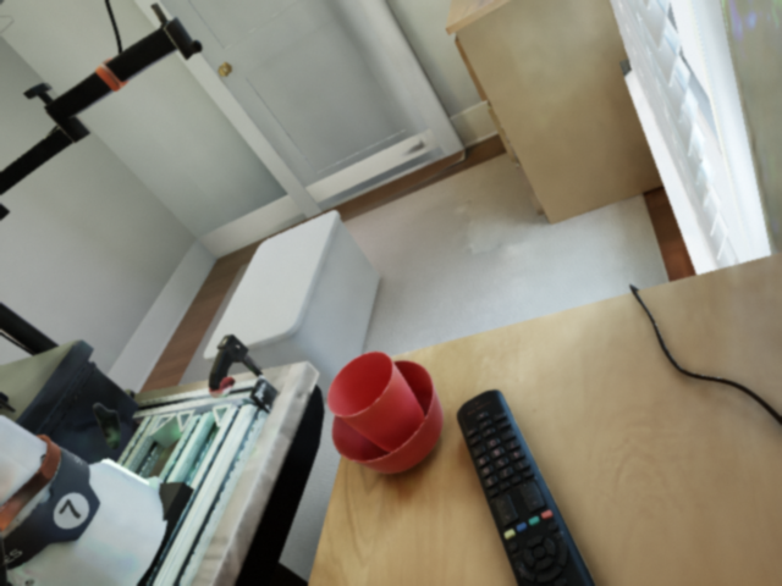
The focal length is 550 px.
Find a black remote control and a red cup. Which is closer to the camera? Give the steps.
Black remote control: at (519, 525), depth ≈ 41.5 cm
Red cup: at (381, 416), depth ≈ 51.0 cm
Comparison: 41.5 < 51.0
Closer: black remote control
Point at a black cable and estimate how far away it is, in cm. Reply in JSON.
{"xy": [668, 357], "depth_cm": 47.0}
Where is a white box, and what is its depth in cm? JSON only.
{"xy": [258, 324], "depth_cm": 182.3}
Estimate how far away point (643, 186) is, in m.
1.798
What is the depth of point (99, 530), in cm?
57.9
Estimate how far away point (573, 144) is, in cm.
174.0
